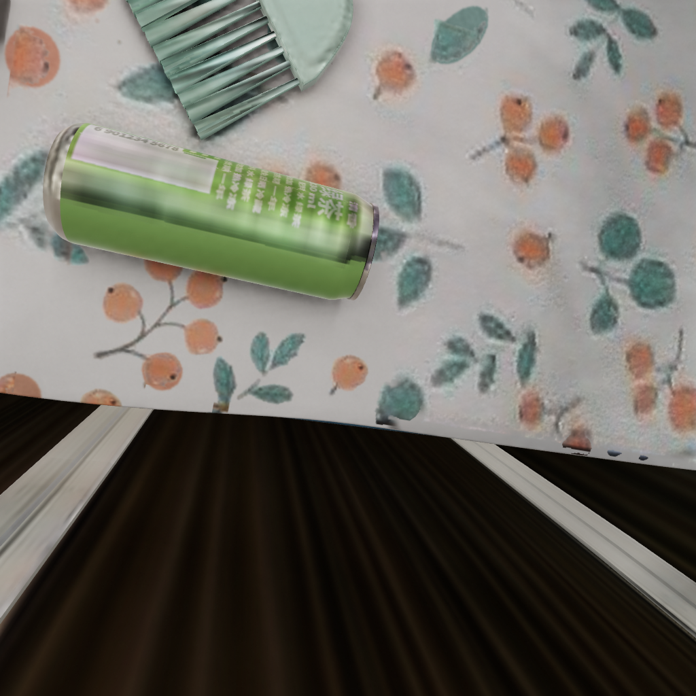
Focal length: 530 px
Operator: Depth to the green brush seen at (315,37), please. Tell me briefly.
Robot: It's about 282 mm away.
Operator: Please report the distance between the lens and the spot at (446,422). Tell me briefly.
Robot: The depth is 340 mm.
Operator: Could you check if the spot at (440,286) is closer to the camera than 800 mm? (Y/N)
Robot: Y
Operator: Report the depth value at the green drink can seen at (143,189). Tell me briefly.
Robot: 236 mm, roughly.
Operator: Which one is closer up, the spot at (548,128) or the spot at (266,695)? Tell me briefly.
Robot: Looks like the spot at (266,695).
Operator: From the camera, how far is the spot at (281,604)? Tell me briefly.
Robot: 294 mm, roughly.
Operator: the camera and the spot at (194,88) less than 600 mm apart? (Y/N)
Robot: Y
Operator: please estimate depth for the spot at (79,249)
Tell me briefly.
Robot: The spot at (79,249) sits about 286 mm away.
